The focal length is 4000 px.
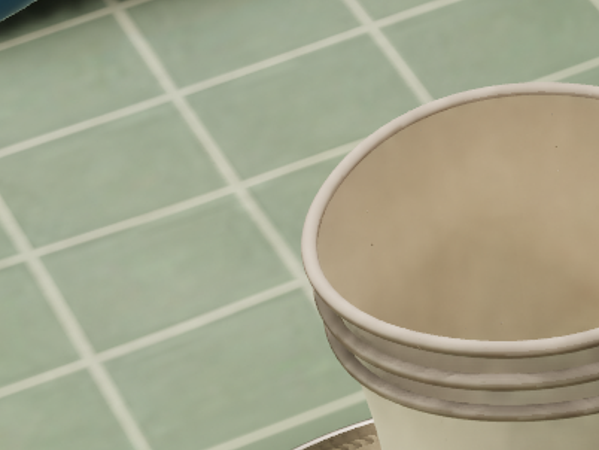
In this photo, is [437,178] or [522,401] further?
[437,178]

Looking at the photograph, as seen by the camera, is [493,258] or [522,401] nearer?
[522,401]

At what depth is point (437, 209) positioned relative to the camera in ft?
2.324

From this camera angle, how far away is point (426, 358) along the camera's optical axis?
65.7 cm

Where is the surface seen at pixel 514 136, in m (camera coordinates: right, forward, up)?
(0.038, 0.707, 0.016)

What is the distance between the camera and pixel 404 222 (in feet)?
2.311

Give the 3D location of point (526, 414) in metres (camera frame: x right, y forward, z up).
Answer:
(0.037, 0.654, -0.031)

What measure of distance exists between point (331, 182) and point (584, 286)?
58 millimetres

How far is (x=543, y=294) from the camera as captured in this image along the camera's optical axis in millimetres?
722

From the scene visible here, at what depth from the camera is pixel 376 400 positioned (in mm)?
674

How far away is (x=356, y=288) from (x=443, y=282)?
0.093ft

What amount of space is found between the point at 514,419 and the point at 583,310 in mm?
71

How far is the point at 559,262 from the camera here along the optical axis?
71.7cm

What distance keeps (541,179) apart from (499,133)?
0.038 ft

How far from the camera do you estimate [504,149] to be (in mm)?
708

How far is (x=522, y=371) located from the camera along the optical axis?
65.2cm

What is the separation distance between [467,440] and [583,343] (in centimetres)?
3.0

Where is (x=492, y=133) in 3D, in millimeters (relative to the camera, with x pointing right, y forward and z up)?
(34, 706, 16)

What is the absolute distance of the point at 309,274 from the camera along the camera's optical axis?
2.193 ft

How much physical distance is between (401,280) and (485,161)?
26 mm
